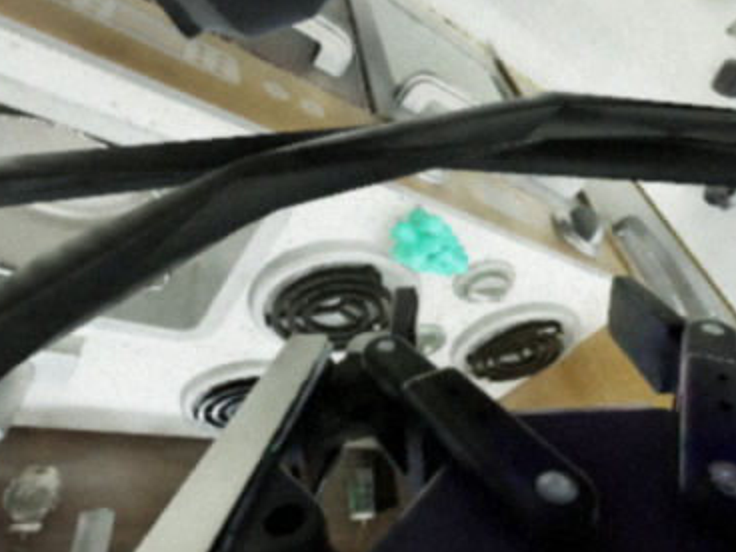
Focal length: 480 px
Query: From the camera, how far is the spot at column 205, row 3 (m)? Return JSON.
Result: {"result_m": 0.027}
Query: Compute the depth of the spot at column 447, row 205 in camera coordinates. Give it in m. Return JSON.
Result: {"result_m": 0.340}
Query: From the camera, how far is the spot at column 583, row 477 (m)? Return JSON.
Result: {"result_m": 0.069}
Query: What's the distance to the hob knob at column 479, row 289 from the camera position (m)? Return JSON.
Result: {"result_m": 0.381}
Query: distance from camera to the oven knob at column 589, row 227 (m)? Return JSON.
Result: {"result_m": 0.425}
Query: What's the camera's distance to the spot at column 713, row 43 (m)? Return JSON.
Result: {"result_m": 0.842}
